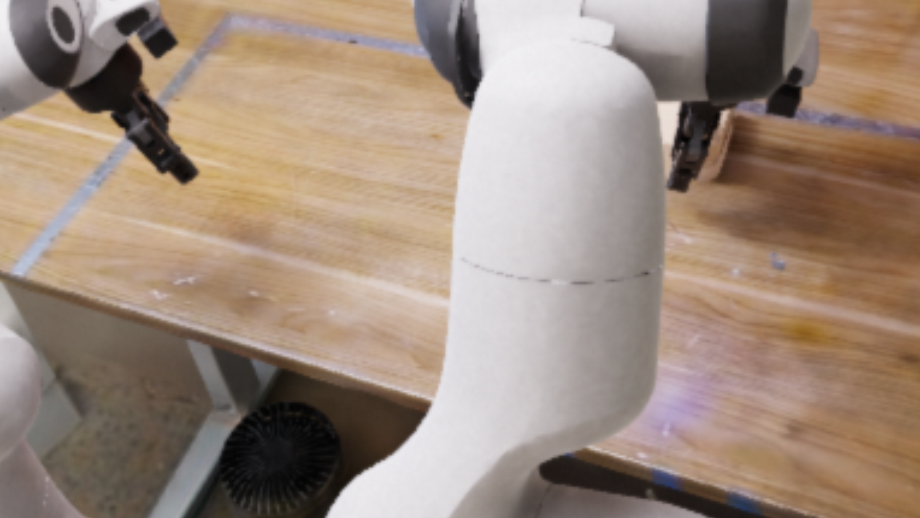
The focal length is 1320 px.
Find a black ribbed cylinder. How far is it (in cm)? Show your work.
Pixel: (273, 475)
Opposite edges: (219, 464), (341, 464)
Size in pixels = 341 − 219 = 122 px
Real size ≈ 20.9 cm
Depth = focal length × real size ÷ size in pixels = 1320 × 20.9 ÷ 122 = 226.1 cm
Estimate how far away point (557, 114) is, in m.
0.628
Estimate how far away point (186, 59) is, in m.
1.684
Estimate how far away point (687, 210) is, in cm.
137.3
